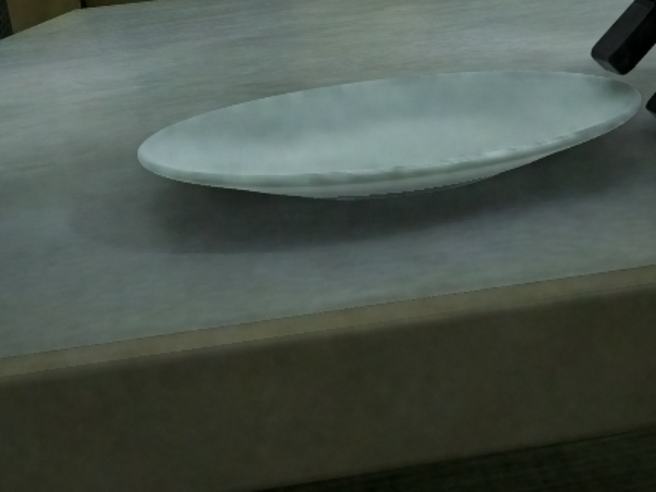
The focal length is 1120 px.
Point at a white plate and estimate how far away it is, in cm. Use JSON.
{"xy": [363, 124], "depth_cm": 35.9}
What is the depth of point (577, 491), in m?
1.002
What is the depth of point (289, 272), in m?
0.240
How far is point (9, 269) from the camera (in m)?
0.264
